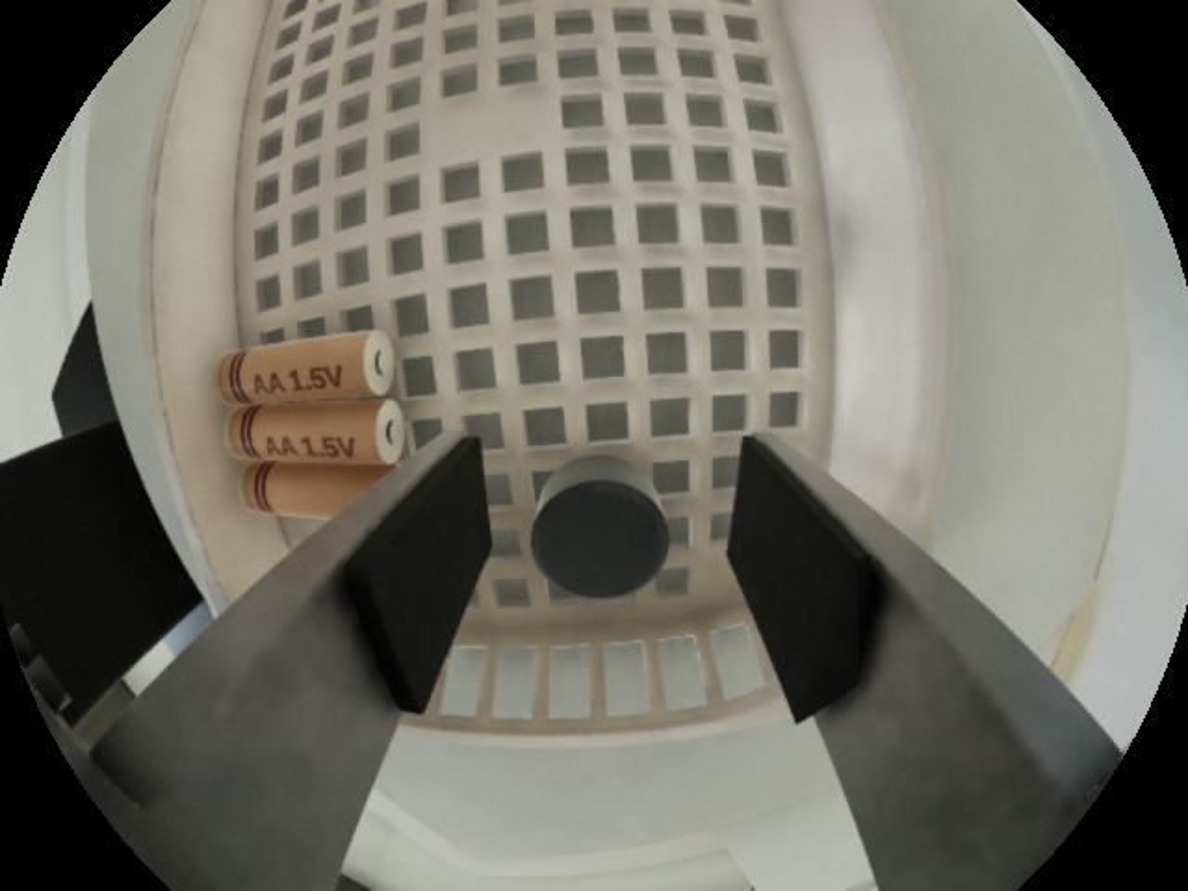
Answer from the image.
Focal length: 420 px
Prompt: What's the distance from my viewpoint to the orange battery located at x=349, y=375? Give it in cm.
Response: 7.5 centimeters from the camera.

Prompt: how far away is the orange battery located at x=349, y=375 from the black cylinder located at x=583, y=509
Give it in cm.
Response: About 5.4 centimeters apart.

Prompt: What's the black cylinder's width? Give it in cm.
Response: Around 2.6 centimeters across.

